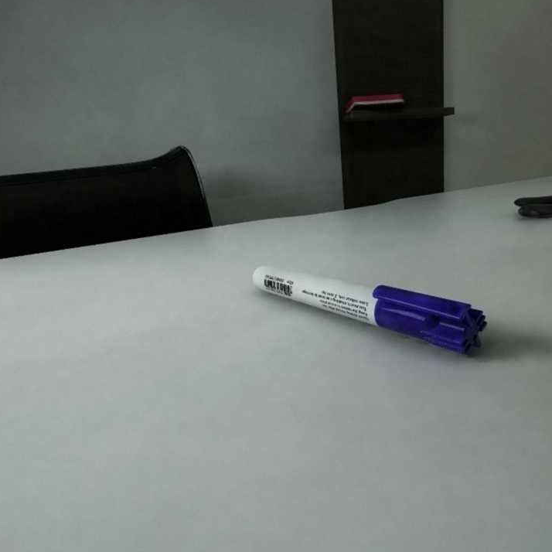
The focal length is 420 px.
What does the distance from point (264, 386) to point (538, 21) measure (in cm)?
149.0

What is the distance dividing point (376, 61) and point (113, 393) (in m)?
1.048

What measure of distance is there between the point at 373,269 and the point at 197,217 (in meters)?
0.430

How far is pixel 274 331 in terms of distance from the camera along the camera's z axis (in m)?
0.182

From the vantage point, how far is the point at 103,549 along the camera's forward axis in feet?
0.268

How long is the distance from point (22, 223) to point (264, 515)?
594 millimetres

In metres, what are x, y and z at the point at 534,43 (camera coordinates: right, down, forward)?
(0.744, -0.668, 1.182)

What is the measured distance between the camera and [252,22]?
0.859m

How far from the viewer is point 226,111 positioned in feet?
2.865

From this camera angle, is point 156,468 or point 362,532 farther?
point 156,468

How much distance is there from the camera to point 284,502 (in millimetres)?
89

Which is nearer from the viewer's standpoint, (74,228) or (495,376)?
(495,376)

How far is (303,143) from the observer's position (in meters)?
0.953

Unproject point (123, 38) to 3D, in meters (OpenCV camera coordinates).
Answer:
(-0.285, -0.445, 0.776)

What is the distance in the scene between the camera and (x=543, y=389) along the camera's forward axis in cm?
11.9

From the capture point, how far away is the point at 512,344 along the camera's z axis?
0.486ft

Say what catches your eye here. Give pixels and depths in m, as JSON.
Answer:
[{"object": "whiteboard marker", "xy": [297, 287], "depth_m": 0.205}]

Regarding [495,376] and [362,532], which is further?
[495,376]
